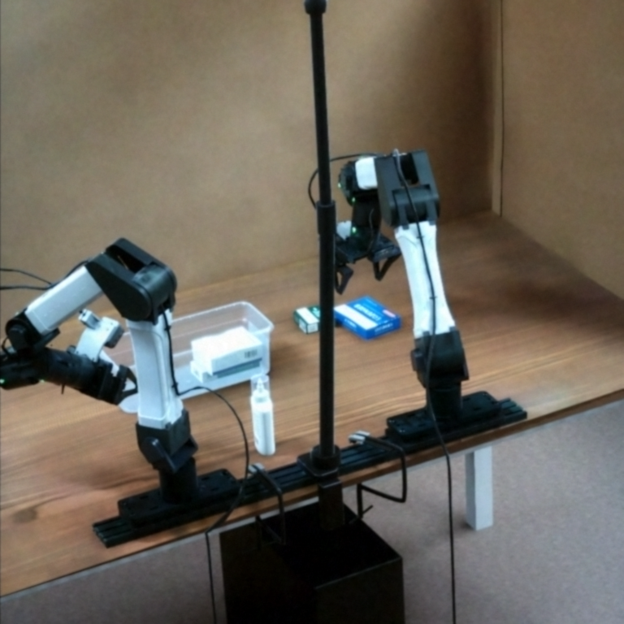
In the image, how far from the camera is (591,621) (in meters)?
4.422

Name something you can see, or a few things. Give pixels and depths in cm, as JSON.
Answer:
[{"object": "white bottle", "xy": [262, 427], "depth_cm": 363.1}]

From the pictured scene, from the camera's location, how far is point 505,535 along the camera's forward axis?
15.518ft

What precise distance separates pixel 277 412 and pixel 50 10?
849mm

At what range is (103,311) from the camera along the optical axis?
4.182m

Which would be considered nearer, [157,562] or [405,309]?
[405,309]

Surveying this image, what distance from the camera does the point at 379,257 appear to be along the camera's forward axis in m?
3.970

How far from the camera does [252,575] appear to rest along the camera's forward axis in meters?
4.124

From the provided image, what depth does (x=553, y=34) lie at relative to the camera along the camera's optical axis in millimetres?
4090

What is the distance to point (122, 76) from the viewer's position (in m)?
3.997

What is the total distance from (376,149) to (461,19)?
314 mm

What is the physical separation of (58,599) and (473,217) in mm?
1224

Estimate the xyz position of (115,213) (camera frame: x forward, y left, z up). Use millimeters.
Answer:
(4107, 382, 192)

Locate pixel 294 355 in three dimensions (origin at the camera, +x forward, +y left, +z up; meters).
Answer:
(3.978, 0.033, -0.082)

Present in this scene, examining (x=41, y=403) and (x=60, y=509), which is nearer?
(x=60, y=509)

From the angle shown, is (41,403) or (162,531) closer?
(162,531)

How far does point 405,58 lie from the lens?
4.267m

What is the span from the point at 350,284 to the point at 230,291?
0.792ft
